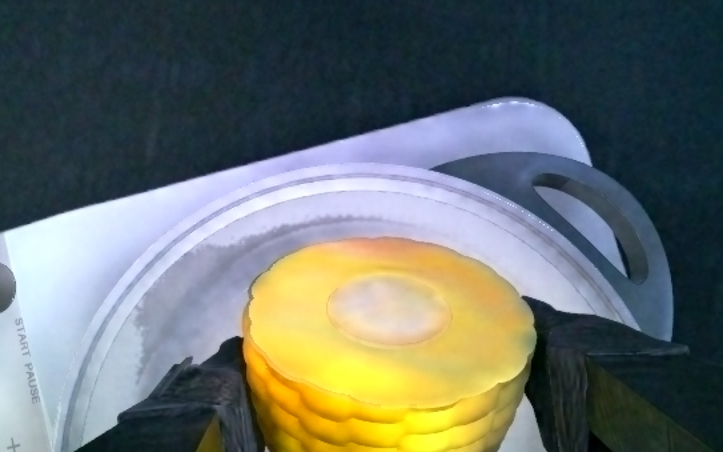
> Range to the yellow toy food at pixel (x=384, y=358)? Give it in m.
0.123 m.
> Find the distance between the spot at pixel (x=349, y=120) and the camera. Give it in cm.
Maybe 28.2 cm.
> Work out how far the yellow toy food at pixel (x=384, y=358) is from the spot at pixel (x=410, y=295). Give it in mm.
Best guess: 14 mm.
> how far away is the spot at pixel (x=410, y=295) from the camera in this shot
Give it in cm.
It's 13.4 cm away.
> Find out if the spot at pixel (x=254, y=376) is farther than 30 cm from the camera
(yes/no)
No
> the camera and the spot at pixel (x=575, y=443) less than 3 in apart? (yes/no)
No
